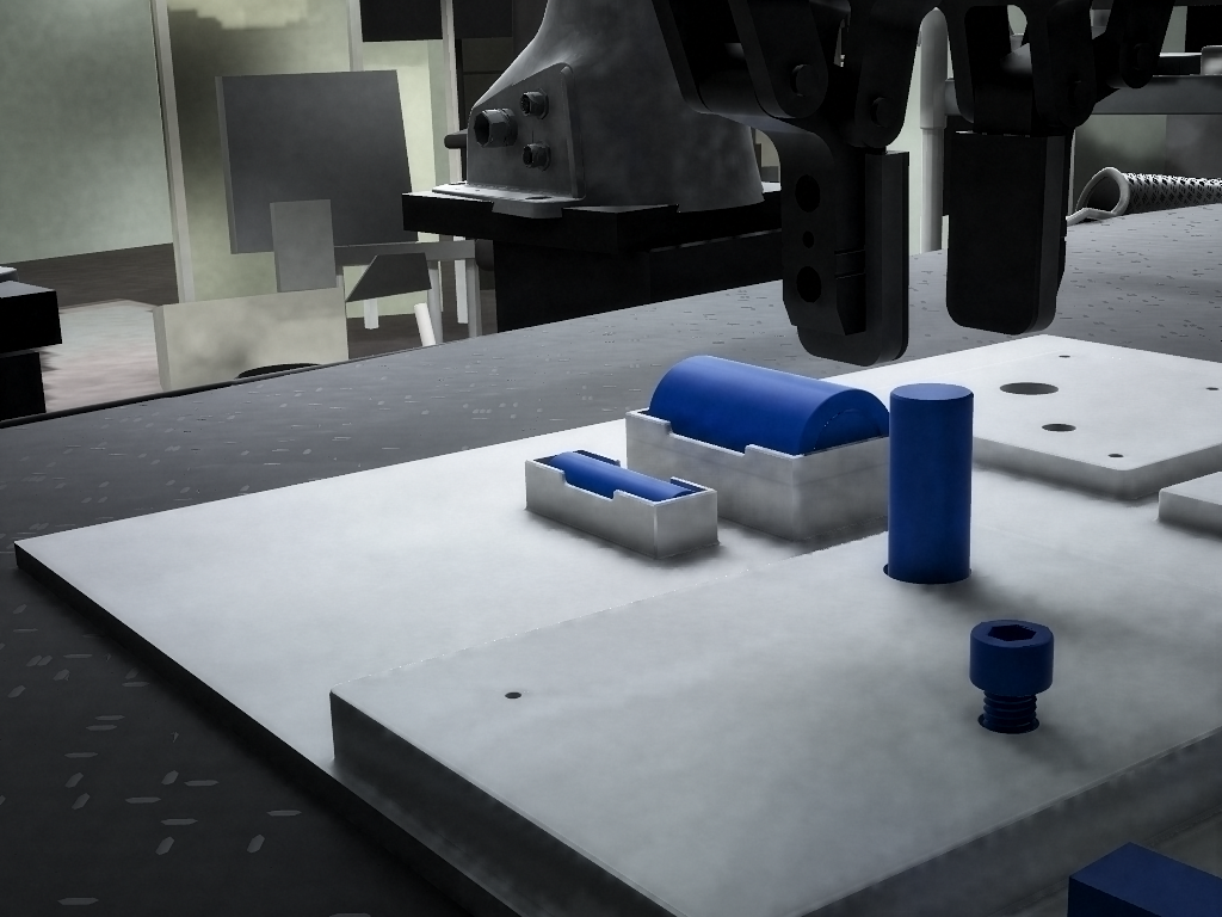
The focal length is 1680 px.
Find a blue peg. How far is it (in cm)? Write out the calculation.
Position in the image: (930, 438)
Opposite edges: (889, 483), (971, 484)
Size in the image = sqrt((971 - 889)^2 + (484 - 483)^2) = 82 px
True size: about 1.5 cm
Depth = focal length * true size / size in the image = 1680 * 1.5 / 82 = 30.7 cm
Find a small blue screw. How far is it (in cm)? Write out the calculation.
Position in the image: (1022, 652)
Opposite edges: (969, 677), (1052, 677)
Size in the image = 1052 - 969 = 83 px
True size: about 1.2 cm
Depth = focal length * true size / size in the image = 1680 * 1.2 / 83 = 24.3 cm
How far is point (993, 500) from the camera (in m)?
0.420
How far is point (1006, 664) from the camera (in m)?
0.249
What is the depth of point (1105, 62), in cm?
31.8
